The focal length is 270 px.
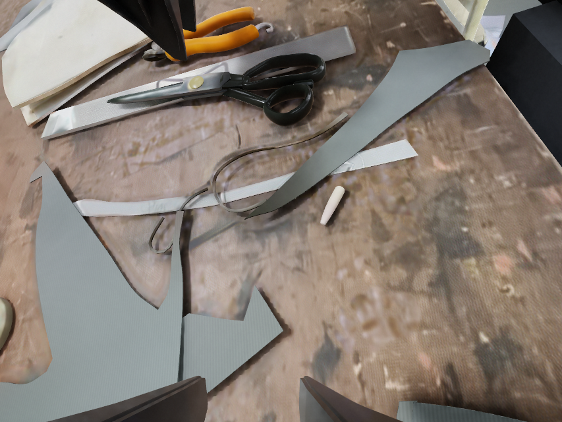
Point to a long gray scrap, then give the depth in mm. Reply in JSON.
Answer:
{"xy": [408, 86], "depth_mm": 255}

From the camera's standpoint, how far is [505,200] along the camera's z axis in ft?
0.660

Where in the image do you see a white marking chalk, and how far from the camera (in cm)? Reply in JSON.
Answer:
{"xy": [327, 214], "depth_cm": 21.7}

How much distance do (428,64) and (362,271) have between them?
0.207 meters

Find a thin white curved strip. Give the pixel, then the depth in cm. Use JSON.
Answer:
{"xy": [105, 207], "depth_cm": 27.8}

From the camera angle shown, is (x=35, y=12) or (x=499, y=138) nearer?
(x=499, y=138)

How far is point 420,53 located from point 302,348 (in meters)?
0.287

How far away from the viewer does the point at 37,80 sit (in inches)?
14.33

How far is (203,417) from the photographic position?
0.250 ft

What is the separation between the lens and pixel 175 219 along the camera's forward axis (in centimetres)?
25.6

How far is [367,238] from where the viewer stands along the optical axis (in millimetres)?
211

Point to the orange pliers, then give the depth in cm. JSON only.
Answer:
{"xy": [234, 37], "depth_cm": 32.0}

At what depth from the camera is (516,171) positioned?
208 mm

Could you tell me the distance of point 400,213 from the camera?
213 mm

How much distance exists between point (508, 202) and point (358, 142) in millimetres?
119

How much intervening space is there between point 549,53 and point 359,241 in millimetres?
242

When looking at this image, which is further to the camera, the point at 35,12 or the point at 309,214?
the point at 35,12

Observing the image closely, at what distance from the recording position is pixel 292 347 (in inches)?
7.54

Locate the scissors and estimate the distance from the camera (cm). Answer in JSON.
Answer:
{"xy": [212, 84], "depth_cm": 29.0}

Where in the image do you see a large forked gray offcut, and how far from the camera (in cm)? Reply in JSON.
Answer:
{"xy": [135, 345], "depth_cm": 21.1}

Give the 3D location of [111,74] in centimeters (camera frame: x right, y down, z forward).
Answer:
(-23.9, -19.2, 37.7)

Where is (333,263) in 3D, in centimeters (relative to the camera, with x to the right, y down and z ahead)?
(4.0, 4.0, 20.9)

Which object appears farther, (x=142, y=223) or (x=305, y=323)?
(x=142, y=223)
